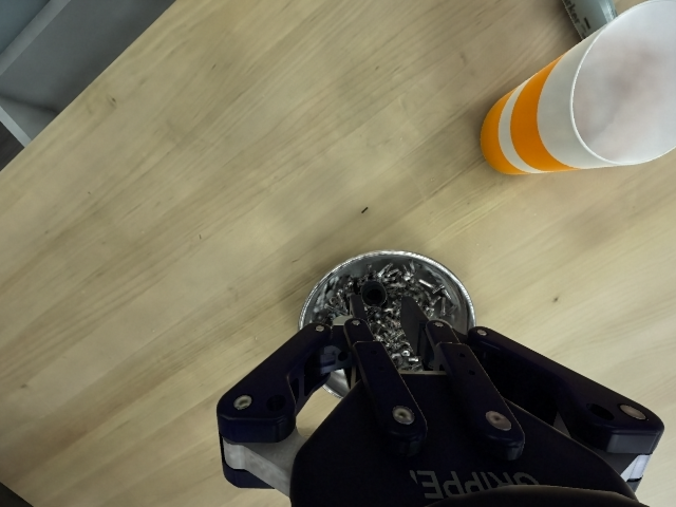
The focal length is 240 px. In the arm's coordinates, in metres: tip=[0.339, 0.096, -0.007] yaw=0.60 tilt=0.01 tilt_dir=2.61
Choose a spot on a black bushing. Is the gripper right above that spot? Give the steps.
Black bushing: pixel (377, 297)
Where the gripper would land: (373, 289)
Offset right in the picture ≈ 0.004 m
Offset up in the picture ≈ -0.007 m
Picture right, in the arm's axes = (cos(yaw), sin(yaw)) = (cos(0.60), sin(0.60)) = (0.825, 0.565)
Picture up, in the arm's axes = (-sin(yaw), cos(yaw)) = (-0.565, 0.825)
Move = offset right × picture right + offset up × picture up = 0.004 × (0.825, 0.565) + (-0.007) × (-0.565, 0.825) = (0.007, -0.004) m
Goal = tip + move = (0.339, 0.096) + (0.007, -0.004) = (0.346, 0.092) m
Distance to move = √(0.007² + (-0.004)²) = 0.008 m
Lined up (within 0.02 m)? 0.008 < 0.02, so yes
